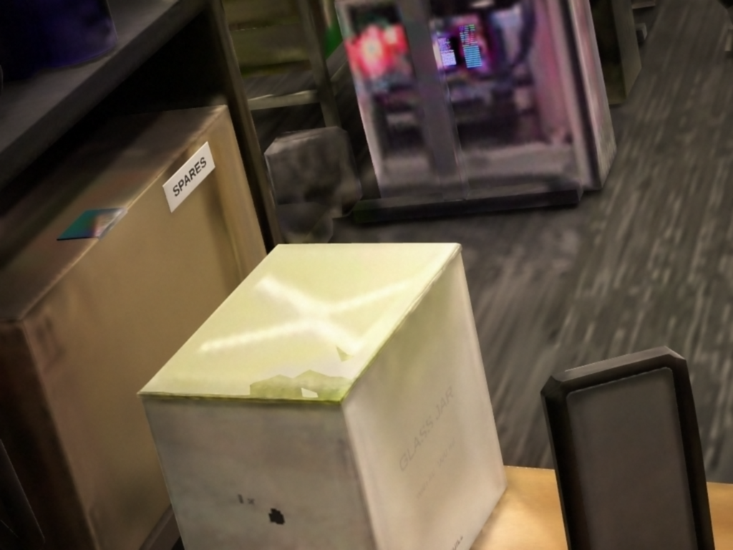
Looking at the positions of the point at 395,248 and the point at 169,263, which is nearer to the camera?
the point at 395,248

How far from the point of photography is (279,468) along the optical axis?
2.854 feet

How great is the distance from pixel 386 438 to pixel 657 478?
0.153m

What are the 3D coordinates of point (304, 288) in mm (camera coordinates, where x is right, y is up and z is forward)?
(-33, -7, 950)

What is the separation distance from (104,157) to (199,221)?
10.9 cm

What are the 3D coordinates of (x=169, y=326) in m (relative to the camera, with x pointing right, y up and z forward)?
(-0.177, -0.047, 1.617)

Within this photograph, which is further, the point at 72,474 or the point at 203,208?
the point at 203,208

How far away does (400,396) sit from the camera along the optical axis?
894 mm

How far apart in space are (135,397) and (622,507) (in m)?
0.828

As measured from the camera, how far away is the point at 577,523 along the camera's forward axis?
2.574ft

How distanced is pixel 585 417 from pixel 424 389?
0.165m

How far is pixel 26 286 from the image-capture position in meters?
1.443

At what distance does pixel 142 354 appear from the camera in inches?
61.65

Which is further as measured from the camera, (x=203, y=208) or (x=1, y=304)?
(x=203, y=208)

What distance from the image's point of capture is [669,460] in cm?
78.0

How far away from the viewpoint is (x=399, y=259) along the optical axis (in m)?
0.957

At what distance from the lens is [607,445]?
0.774 metres

